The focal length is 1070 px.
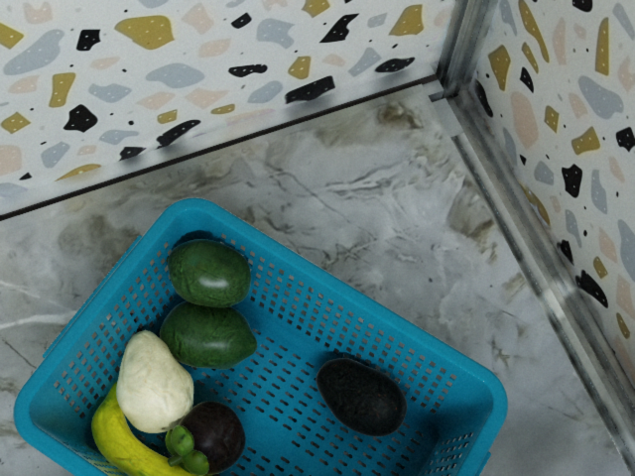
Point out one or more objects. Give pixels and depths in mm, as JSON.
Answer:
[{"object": "turquoise plastic basket", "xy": [471, 398], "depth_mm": 937}, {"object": "cream coloured fruit", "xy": [146, 382], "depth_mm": 938}, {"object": "dark green fruit", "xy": [223, 333], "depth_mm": 963}, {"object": "dark purple mangosteen", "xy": [210, 438], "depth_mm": 926}, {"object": "black avocado", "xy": [367, 401], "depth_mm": 953}]

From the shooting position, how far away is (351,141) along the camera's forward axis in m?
1.137

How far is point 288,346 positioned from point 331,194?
0.574ft

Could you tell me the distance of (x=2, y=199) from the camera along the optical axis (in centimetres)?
109.4

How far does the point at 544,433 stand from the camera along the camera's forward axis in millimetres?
1008

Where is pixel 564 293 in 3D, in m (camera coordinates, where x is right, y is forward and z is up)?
(0.261, 1.130, -0.058)

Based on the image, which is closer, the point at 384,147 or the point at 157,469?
the point at 157,469

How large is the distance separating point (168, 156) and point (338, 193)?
0.608 ft

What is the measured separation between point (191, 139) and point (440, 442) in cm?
41.4

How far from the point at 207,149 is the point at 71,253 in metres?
0.183

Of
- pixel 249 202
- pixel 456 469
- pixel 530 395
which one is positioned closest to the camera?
pixel 456 469

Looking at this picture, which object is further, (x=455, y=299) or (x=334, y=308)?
(x=455, y=299)

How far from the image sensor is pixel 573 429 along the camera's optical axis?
1.012 meters

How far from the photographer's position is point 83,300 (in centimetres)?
103.8

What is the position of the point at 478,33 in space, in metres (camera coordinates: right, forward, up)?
(0.170, 1.123, 0.215)

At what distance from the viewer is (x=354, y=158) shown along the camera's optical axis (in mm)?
1128

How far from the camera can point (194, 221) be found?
0.981 meters

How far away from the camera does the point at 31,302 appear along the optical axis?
40.73 inches
